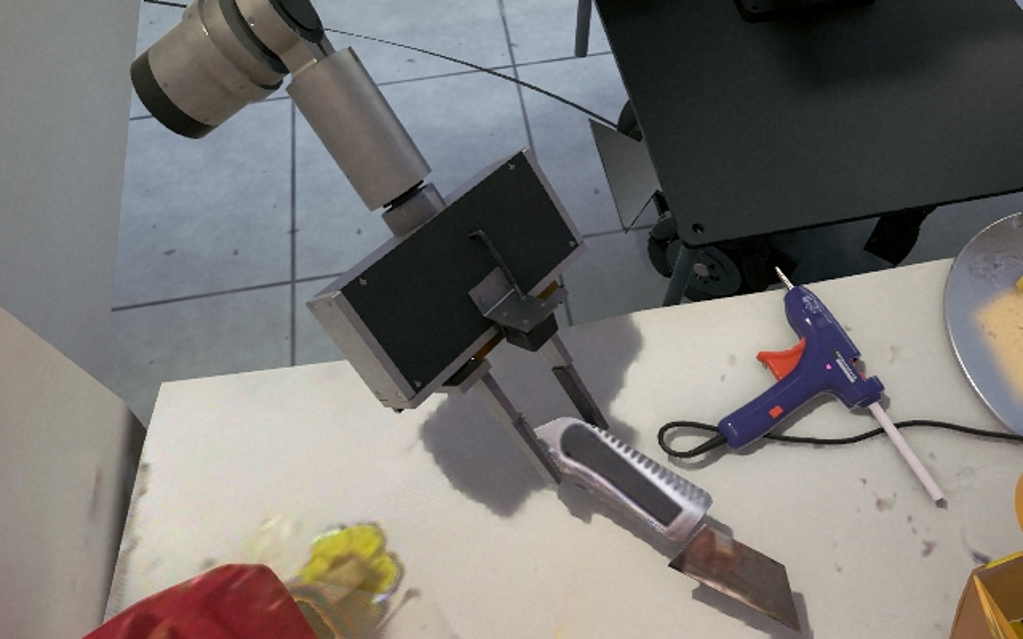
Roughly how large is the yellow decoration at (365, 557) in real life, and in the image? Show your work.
Actual size ≈ 5.3 cm
Opposite edges: (316, 547), (394, 563)
Size in pixels = √((394 - 316)² + (563 - 547)²) = 80 px
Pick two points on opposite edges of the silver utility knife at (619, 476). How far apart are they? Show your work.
Actual size ≈ 11.5 cm
Opposite edges: (539, 426), (695, 524)
Size in pixels = √((695 - 539)² + (524 - 426)²) = 184 px
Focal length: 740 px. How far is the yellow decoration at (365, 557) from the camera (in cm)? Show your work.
Depth = focal length × actual size / size in pixels = 740 × 5.3 / 80 = 49.0 cm
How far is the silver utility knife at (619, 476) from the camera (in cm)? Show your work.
Depth = focal length × actual size / size in pixels = 740 × 11.5 / 184 = 46.2 cm
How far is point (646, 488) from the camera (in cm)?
47.3
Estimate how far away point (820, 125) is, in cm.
81.5
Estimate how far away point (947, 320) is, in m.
0.581
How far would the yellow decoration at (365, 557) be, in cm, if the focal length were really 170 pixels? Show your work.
Depth = focal length × actual size / size in pixels = 170 × 5.3 / 80 = 11.3 cm
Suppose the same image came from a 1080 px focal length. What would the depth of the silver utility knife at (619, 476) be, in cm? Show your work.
Depth = focal length × actual size / size in pixels = 1080 × 11.5 / 184 = 67.5 cm
